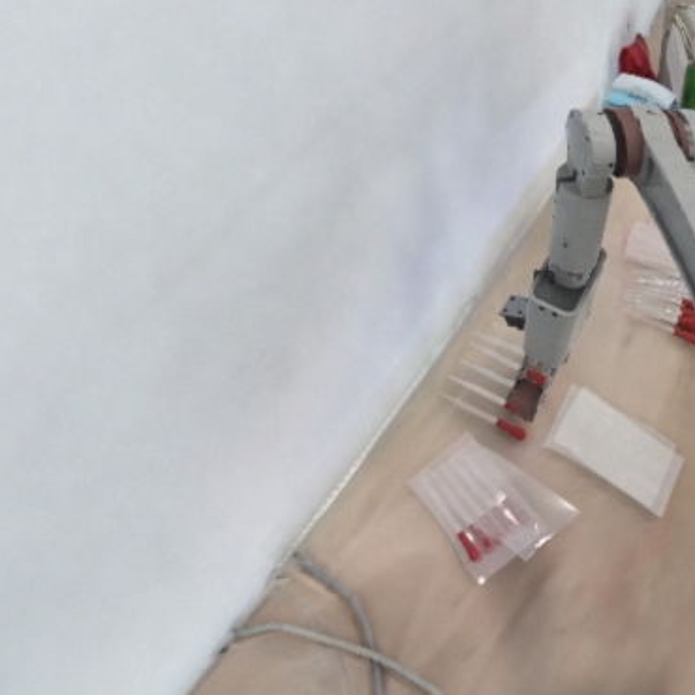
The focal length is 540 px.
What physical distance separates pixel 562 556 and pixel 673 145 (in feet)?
1.354

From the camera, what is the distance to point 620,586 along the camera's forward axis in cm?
47.1

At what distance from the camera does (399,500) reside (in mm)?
581

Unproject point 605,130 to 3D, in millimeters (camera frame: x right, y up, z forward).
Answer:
(156, 136, 284)

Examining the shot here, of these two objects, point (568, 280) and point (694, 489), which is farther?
point (694, 489)

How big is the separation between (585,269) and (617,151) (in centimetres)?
10.9

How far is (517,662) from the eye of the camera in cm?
45.2

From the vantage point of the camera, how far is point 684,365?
598mm

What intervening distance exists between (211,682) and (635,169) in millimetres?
620

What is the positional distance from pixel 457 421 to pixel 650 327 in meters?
0.300

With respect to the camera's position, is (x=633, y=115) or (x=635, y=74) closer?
(x=633, y=115)

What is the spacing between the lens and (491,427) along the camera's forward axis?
0.609m

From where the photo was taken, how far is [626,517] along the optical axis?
1.680 ft

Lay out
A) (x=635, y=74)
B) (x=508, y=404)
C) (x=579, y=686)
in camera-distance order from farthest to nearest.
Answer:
(x=635, y=74), (x=508, y=404), (x=579, y=686)

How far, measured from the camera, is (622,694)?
407mm

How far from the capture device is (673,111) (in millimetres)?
284

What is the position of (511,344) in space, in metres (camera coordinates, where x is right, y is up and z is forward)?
(0.210, 0.009, 0.668)

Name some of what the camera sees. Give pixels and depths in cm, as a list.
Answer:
- translucent plastic bag (521, 523): 51.4 cm
